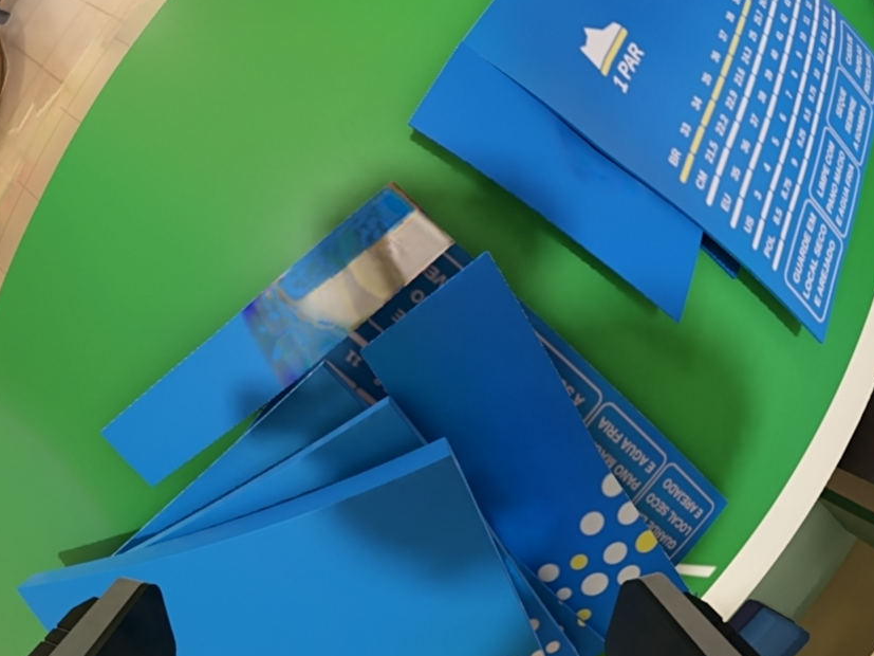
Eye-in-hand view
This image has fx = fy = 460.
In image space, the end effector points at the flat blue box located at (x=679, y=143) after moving up.
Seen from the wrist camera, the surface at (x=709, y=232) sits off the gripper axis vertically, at 92 mm up.
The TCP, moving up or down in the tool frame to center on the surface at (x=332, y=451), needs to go 15 mm down.
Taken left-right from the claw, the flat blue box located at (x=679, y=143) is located 169 mm to the right.
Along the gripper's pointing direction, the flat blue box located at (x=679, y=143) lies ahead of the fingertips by 149 mm.
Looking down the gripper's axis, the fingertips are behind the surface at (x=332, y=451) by 132 mm.
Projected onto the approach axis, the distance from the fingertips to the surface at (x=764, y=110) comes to 144 mm.
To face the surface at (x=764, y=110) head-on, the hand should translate 249 mm to the right and 179 mm up.
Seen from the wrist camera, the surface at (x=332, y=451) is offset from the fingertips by 25 mm to the left.
